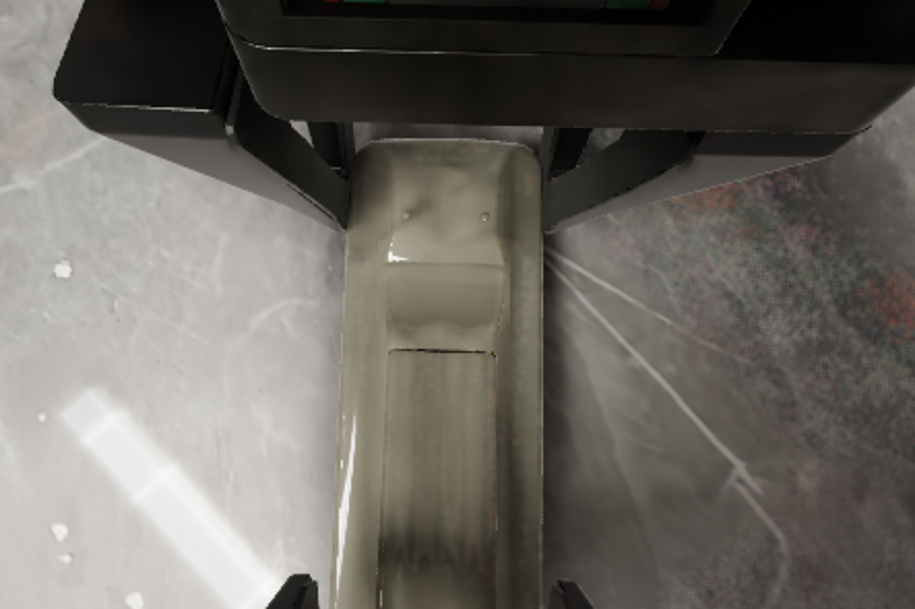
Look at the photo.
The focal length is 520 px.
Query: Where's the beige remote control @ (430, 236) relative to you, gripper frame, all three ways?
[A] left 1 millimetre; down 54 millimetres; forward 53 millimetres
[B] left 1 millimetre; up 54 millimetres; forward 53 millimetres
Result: B
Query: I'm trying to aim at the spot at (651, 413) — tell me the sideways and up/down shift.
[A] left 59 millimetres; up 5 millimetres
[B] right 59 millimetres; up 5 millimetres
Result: B
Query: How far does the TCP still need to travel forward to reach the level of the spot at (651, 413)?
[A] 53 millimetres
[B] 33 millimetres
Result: A
